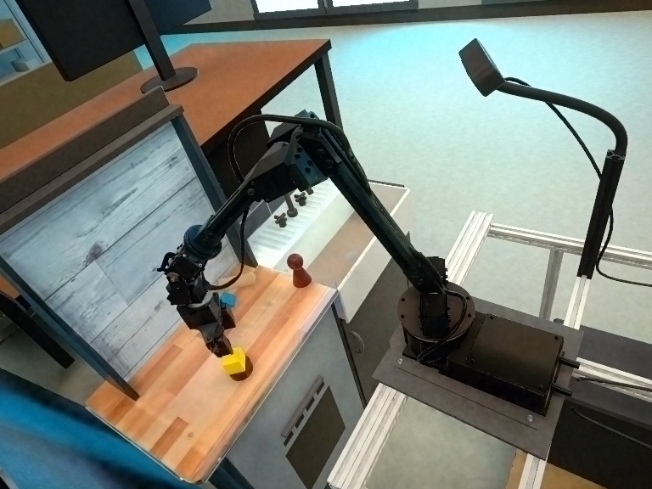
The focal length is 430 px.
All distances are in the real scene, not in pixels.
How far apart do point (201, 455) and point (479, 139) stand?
1.92 meters

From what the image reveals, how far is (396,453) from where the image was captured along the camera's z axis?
1.10 metres

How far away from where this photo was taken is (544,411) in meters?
0.51

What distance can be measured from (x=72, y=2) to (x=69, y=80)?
0.663 ft

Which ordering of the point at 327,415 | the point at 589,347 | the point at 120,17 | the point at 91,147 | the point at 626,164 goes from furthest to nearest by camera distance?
the point at 626,164 > the point at 120,17 > the point at 327,415 > the point at 589,347 > the point at 91,147

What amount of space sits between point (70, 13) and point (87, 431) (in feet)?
3.51

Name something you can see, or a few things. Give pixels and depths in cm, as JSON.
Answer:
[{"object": "yellow cube", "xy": [233, 365], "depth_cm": 69.8}]

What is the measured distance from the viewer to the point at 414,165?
6.734 feet

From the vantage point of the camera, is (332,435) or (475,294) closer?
(332,435)

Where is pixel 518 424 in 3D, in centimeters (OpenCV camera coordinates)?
(23.0, 21.6, 51.5)

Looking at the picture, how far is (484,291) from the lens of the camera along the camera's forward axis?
1.42 m

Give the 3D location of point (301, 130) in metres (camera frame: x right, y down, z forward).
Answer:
(-0.024, -0.111, 0.419)

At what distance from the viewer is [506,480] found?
1005 millimetres

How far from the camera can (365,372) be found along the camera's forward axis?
107.8 cm

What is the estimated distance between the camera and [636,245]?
4.679 ft

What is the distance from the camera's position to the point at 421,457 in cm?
108.3

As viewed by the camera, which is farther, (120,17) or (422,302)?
(120,17)

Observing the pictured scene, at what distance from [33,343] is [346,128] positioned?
1.83 m
